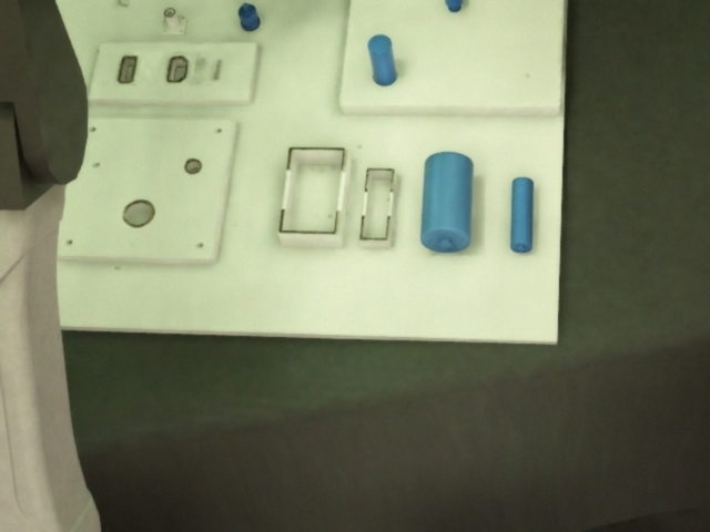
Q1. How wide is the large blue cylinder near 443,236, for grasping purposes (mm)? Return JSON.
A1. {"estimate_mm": 32}

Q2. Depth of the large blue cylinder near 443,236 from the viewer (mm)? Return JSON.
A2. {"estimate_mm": 915}

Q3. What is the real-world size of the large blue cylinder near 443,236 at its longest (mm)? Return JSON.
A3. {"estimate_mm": 65}

